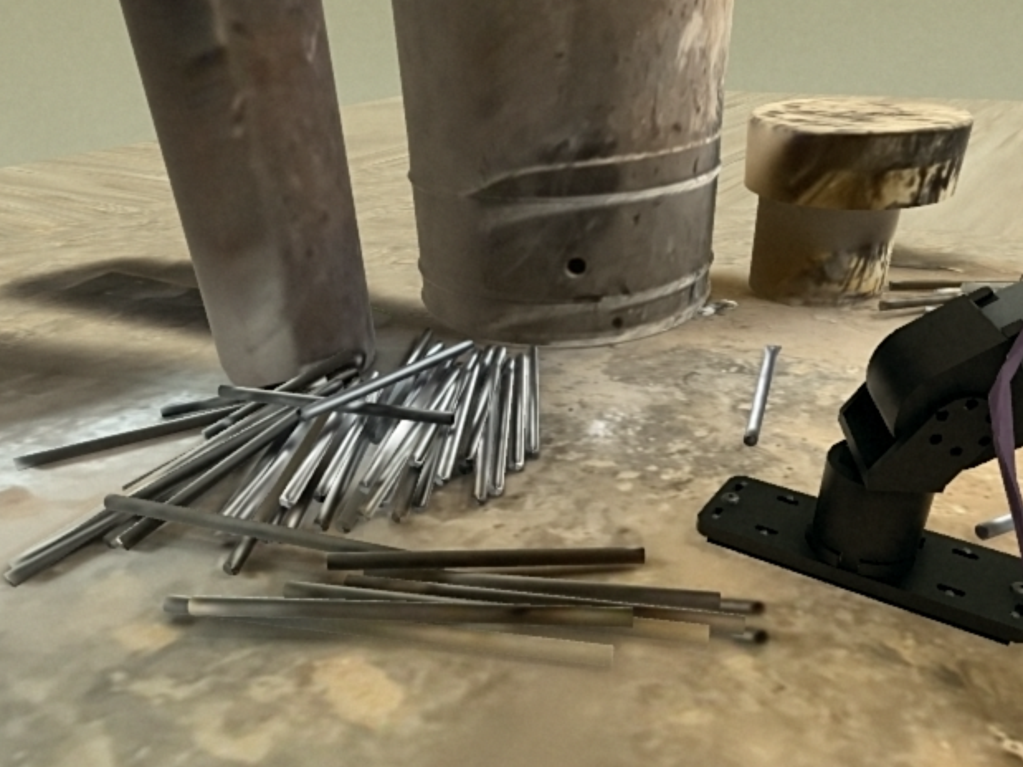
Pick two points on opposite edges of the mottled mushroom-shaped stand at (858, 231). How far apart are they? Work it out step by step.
Real size ≈ 23.2 cm
Edge pixels: (858, 97), (858, 305)
Size in the image = 305 - 97 = 208 px
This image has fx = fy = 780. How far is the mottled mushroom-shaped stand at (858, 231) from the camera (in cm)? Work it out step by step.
Depth = focal length * real size / size in the image = 780 * 23.2 / 208 = 87.0 cm
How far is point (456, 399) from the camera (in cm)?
68.0
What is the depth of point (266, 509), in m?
0.56
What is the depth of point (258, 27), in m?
0.58
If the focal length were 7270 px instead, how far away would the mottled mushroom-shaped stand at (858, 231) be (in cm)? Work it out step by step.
Depth = focal length * real size / size in the image = 7270 * 23.2 / 208 = 810.9 cm
